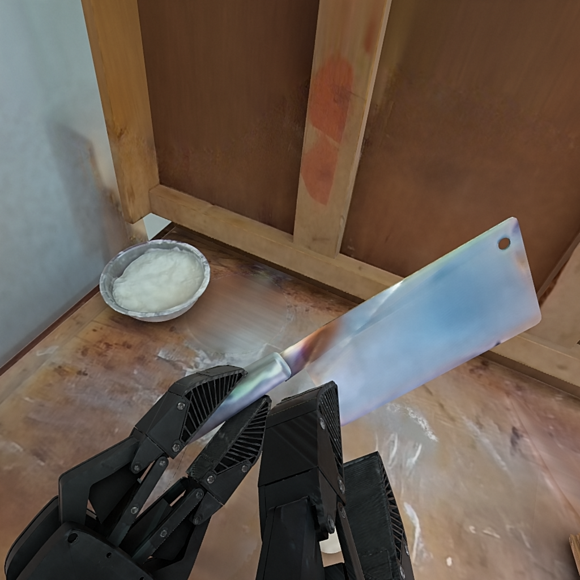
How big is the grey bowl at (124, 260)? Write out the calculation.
Real size ≈ 15.0 cm
Opposite edges: (99, 280), (209, 280)
Size in the image = 209 − 99 = 110 px
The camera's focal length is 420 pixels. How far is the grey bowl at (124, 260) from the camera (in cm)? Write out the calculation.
Depth = focal length × real size / size in the image = 420 × 15.0 / 110 = 57.3 cm
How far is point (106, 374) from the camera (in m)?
0.54
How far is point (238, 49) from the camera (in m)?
0.48
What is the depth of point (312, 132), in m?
0.48
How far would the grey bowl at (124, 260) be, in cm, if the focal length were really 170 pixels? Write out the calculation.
Depth = focal length × real size / size in the image = 170 × 15.0 / 110 = 23.2 cm
